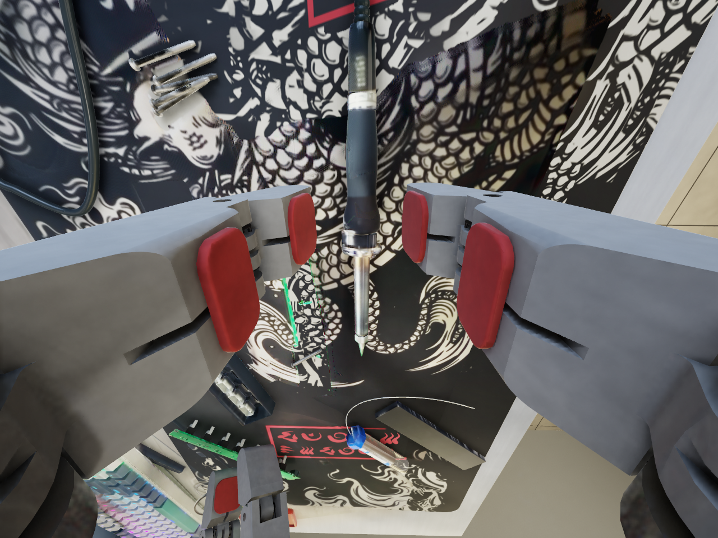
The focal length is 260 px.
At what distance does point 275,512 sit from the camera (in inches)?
9.79

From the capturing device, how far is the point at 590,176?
15.6cm

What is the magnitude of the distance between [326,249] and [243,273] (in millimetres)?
114

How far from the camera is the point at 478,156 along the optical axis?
15.1cm

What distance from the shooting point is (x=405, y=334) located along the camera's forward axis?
0.223m

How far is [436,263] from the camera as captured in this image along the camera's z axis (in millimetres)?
109

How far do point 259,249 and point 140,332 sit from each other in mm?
60

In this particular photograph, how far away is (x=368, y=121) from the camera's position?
0.425 ft

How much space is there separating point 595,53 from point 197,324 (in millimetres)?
206

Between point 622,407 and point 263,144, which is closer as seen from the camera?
point 622,407

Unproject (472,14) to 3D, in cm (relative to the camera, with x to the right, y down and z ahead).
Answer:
(5.3, -12.0, 12.0)

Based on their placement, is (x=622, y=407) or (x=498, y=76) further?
(x=498, y=76)

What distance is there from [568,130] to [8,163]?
0.333 meters

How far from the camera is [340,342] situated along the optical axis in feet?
0.751

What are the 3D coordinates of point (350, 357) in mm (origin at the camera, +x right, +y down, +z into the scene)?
(-8, 82, 239)

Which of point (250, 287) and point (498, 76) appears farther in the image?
point (498, 76)

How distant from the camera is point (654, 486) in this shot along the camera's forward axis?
0.117 ft
